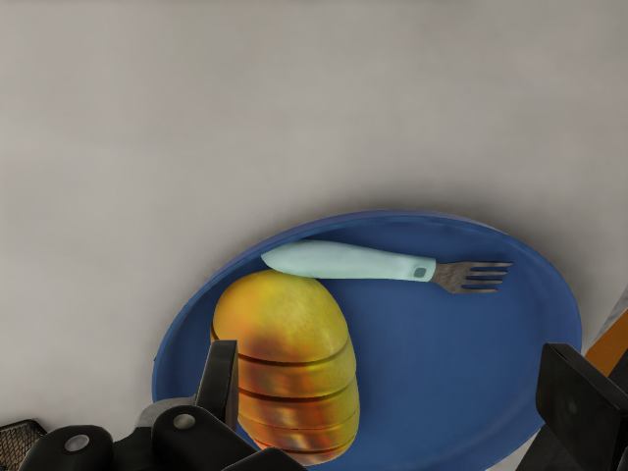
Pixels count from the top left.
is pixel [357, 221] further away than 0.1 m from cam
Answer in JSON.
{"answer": true}
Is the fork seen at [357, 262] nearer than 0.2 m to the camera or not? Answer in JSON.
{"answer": false}
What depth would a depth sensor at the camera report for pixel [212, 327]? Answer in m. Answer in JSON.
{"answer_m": 0.298}
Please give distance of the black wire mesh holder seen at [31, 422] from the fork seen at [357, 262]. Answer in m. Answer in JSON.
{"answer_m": 0.228}
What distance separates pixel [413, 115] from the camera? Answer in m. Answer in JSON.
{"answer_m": 0.253}
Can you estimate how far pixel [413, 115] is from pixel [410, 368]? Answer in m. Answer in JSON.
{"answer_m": 0.165}
